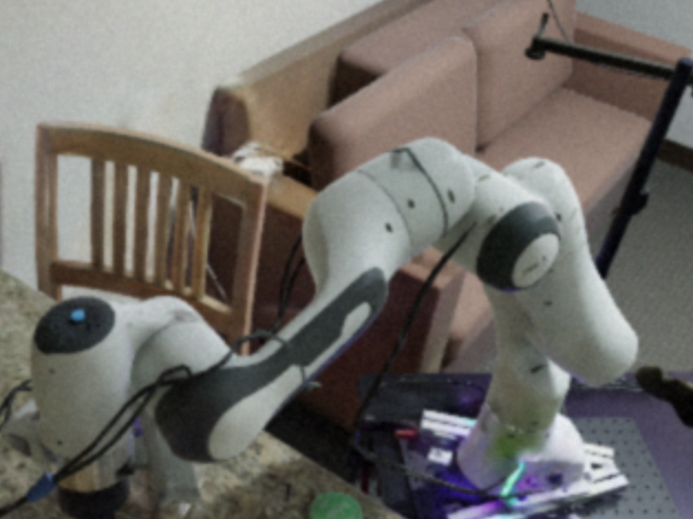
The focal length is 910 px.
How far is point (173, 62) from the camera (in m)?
2.144
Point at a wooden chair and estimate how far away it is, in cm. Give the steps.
Pixel: (104, 140)
Endpoints: (35, 199), (257, 258)
Span in pixels = sqrt((257 - 35)**2 + (258 - 199)**2) = 230 px
Actual span ~ 47.3 cm
Distance = focal length * actual span / span in pixels = 910 * 47.3 / 230 = 187.1 cm
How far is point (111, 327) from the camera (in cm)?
78.3
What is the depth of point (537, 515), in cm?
146.6
